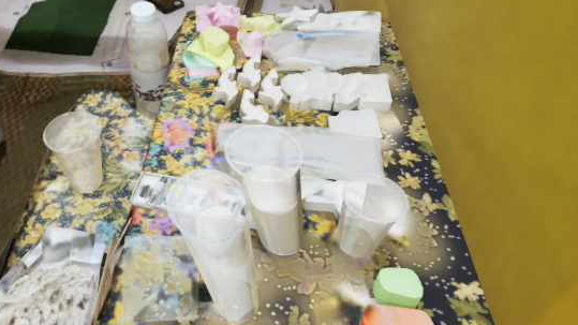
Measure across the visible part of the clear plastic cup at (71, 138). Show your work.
Physical size: about 12.5 cm
Opposite edges: (71, 111), (73, 189)
Size in the image = sqrt((73 - 71)^2 + (189 - 111)^2) = 78 px
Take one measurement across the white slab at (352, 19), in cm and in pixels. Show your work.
Physical size: about 9.0 cm
Opposite edges: (330, 16), (380, 24)
Size in the image = sqrt((380 - 330)^2 + (24 - 16)^2) = 51 px
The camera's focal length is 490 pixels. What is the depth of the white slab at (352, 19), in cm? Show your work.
Depth = focal length * physical size / size in the image = 490 * 9.0 / 51 = 86.5 cm
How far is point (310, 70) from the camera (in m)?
0.789
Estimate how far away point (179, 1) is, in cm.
150.5
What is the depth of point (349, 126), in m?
0.699
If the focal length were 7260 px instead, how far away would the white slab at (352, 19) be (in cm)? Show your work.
Depth = focal length * physical size / size in the image = 7260 * 9.0 / 51 = 1281.2 cm
